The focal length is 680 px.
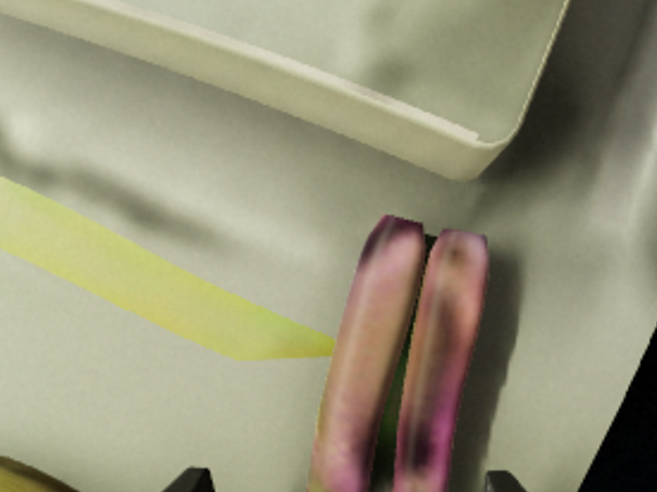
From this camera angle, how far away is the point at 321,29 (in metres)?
0.076

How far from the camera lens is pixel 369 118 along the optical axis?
0.084 meters

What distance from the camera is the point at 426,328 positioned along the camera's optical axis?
0.092m

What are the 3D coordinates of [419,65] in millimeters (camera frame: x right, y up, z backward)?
(10, 21, -75)

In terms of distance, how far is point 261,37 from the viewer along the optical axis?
7.6cm

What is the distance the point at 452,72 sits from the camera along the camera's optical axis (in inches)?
2.92

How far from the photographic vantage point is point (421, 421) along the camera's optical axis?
0.301ft

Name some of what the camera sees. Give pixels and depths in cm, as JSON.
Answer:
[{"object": "pink thread snips", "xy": [388, 443], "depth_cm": 9.7}, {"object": "grey work board", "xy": [378, 60], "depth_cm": 7.5}]

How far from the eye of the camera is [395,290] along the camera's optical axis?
91 mm

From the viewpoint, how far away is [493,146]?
0.074 metres
